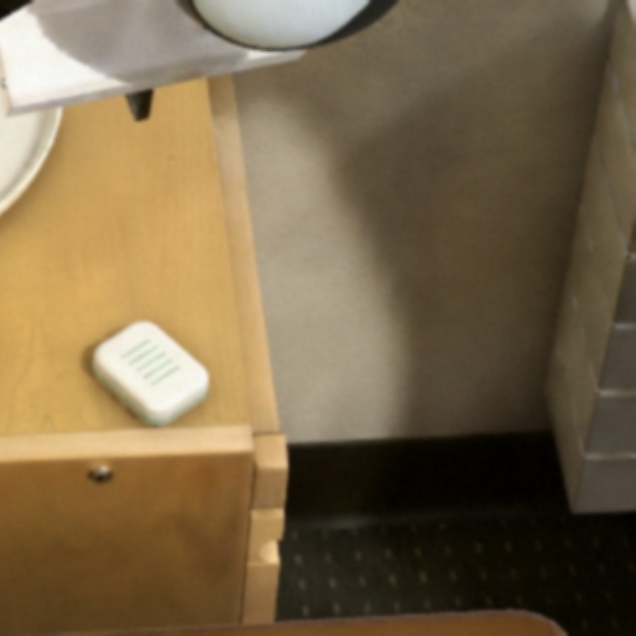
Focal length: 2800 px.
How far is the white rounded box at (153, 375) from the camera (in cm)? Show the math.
Actual size ≈ 5.8 cm
Endpoints: (112, 338), (190, 409)
Size in the image = √((190 − 112)² + (409 − 338)²) = 105 px
Depth = focal length × actual size ÷ size in the image = 2800 × 5.8 ÷ 105 = 154.7 cm
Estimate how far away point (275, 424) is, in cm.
152.7
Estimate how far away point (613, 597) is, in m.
2.290
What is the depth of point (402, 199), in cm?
204.8
